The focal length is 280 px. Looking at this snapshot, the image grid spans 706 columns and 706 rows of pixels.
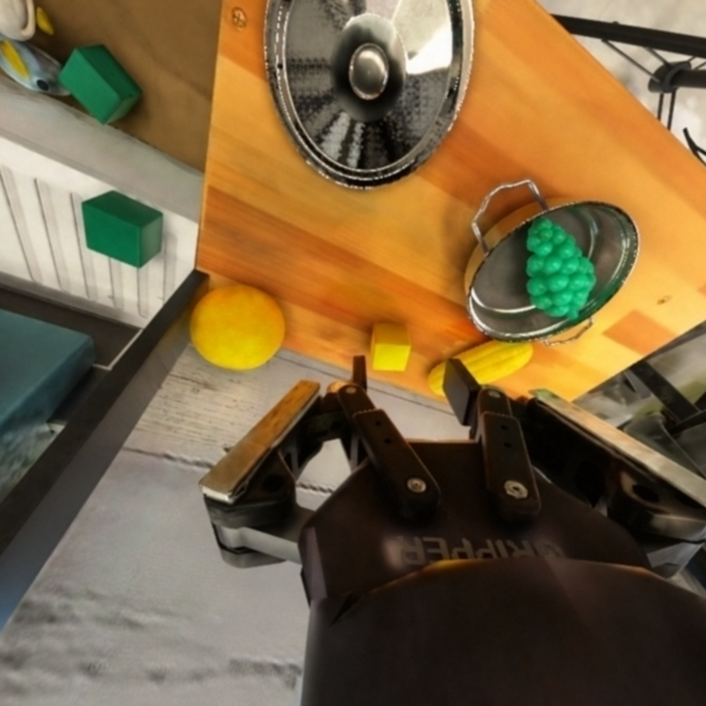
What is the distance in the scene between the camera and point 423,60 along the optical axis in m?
0.14

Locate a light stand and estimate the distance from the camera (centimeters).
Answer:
(704, 47), 35.1 centimeters

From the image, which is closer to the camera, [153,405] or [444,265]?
[153,405]

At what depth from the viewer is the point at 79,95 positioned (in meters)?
0.21

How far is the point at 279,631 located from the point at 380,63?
0.897 ft

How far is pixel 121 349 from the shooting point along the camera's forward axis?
23.0 centimetres

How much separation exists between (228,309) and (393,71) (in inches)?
6.07

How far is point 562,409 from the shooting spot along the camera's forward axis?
0.11 meters

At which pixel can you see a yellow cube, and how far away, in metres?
(393, 357), 0.234 metres

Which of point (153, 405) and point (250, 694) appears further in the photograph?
point (153, 405)

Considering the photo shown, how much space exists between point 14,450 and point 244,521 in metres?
0.17

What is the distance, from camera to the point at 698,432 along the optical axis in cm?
53.1

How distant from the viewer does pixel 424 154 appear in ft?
0.53

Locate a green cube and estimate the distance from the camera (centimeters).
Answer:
[141,237], 17.2 centimeters

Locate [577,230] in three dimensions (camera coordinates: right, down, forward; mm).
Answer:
(151, -82, 191)

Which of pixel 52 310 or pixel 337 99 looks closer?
pixel 337 99

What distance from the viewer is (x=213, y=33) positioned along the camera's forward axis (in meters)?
0.20

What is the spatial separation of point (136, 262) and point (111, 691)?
0.21 m

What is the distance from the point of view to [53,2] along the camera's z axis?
19.3 centimetres

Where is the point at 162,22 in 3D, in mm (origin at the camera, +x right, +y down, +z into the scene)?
(-126, -219, 195)
